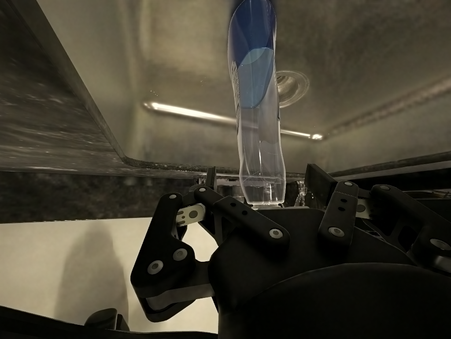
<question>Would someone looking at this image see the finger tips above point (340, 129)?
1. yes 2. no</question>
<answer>2</answer>
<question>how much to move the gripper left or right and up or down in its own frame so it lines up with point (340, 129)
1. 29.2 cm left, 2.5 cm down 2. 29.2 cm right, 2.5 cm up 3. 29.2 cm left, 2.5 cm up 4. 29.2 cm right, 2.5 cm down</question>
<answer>4</answer>
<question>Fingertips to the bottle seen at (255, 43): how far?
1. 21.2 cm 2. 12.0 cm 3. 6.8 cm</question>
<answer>2</answer>
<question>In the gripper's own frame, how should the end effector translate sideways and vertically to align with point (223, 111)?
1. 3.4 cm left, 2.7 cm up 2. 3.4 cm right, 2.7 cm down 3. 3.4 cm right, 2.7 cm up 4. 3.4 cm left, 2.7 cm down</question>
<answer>1</answer>
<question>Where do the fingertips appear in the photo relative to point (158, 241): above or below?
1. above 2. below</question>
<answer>1</answer>
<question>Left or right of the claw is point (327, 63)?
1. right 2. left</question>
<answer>1</answer>
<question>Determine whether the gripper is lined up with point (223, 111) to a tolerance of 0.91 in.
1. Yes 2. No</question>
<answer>2</answer>
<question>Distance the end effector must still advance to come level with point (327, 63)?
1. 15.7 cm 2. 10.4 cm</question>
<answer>1</answer>
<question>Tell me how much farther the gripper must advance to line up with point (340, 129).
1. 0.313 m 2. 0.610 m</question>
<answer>1</answer>
